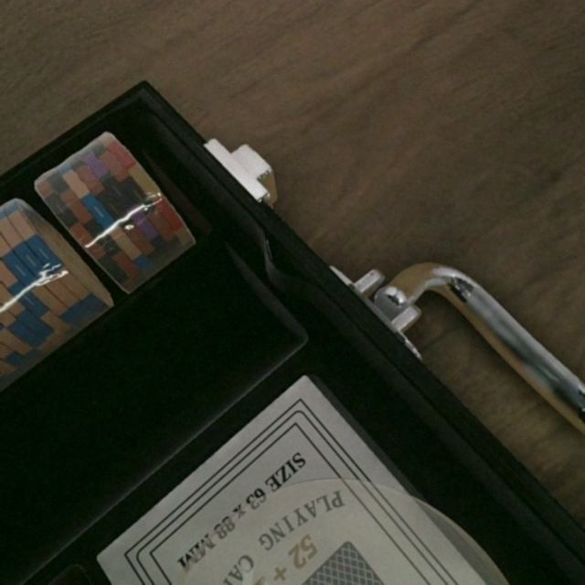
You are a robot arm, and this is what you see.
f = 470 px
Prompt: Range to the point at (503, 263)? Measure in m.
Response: 0.156 metres

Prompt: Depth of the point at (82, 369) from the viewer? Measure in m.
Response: 0.137 metres

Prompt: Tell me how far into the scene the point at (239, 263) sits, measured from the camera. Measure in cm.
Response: 14.2 centimetres

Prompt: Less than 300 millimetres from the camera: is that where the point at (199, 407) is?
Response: Yes

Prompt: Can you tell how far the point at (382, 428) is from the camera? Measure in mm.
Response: 117 millimetres

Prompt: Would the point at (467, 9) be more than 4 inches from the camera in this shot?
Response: Yes

